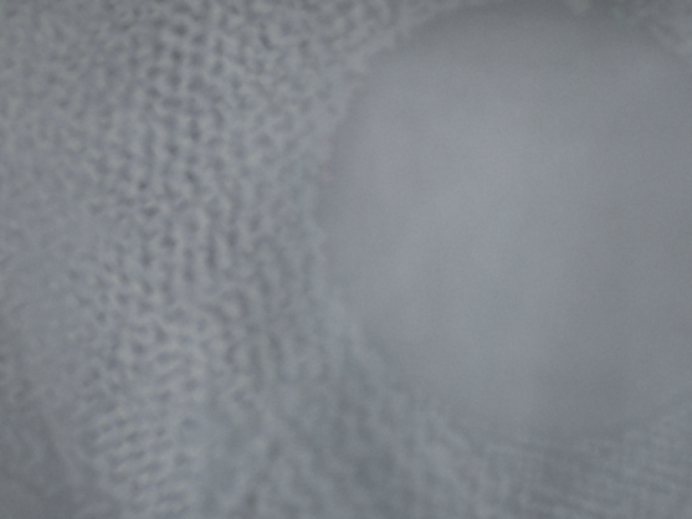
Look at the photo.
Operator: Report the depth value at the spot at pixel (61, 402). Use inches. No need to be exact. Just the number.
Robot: 7
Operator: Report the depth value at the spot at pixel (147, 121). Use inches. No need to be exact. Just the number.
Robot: 7
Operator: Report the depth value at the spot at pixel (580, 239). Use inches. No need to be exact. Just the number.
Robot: 7
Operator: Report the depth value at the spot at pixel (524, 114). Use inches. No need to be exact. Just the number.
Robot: 7
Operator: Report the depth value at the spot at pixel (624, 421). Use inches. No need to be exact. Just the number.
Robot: 7
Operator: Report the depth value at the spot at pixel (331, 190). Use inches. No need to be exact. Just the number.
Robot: 7
